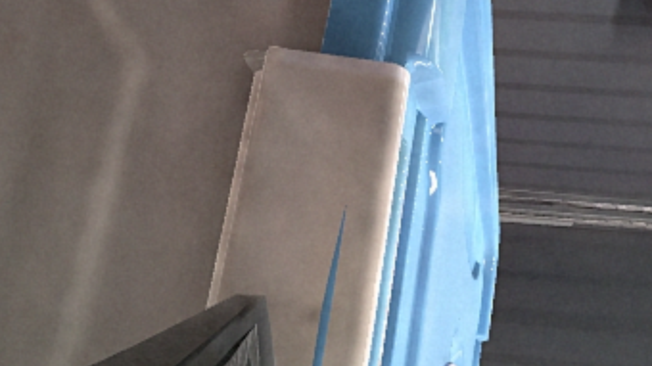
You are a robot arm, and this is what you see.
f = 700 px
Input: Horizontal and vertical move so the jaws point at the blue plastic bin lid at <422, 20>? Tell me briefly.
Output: The move is 0.6 cm left and 2.8 cm up.
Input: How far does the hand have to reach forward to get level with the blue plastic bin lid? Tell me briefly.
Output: About 5.4 cm, forward only.
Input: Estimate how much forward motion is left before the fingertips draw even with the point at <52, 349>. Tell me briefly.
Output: About 3.4 cm along the axis.
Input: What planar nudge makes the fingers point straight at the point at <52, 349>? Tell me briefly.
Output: I'd say 7.6 cm left and 2.8 cm down.
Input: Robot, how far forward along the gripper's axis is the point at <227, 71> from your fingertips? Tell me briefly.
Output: Looks like 6.7 cm.
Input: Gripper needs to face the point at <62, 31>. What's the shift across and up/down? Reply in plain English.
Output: Needs 8.5 cm left and 1.9 cm up to point at the point at <62, 31>.
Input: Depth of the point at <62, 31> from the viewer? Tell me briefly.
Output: About 15.4 cm.
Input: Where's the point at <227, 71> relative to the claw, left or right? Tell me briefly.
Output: Left, that's it.
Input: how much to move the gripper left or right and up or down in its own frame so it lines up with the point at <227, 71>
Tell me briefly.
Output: The gripper should go 4.5 cm left and 1.6 cm up.
